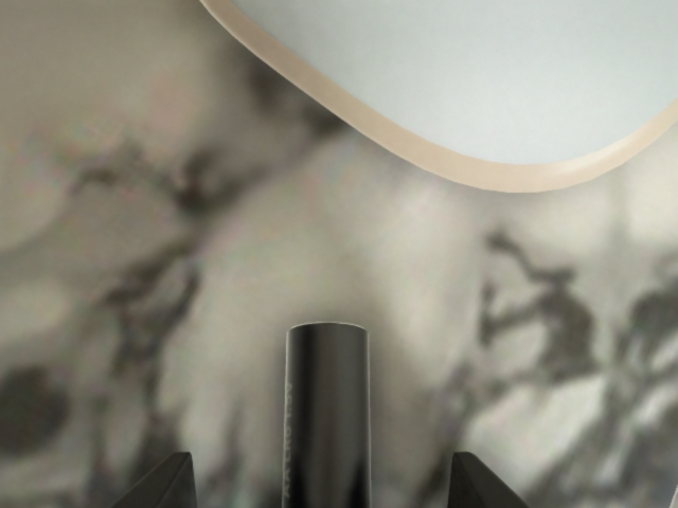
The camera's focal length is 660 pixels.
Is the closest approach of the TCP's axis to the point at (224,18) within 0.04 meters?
No
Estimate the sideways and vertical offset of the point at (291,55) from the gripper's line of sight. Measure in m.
left by 0.005, up by 0.062
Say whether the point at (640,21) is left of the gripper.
No
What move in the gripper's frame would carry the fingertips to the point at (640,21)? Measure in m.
right by 0.049, up by 0.068, forward by 0.024
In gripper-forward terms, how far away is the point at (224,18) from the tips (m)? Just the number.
0.045
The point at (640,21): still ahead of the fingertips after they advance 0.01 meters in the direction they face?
Yes
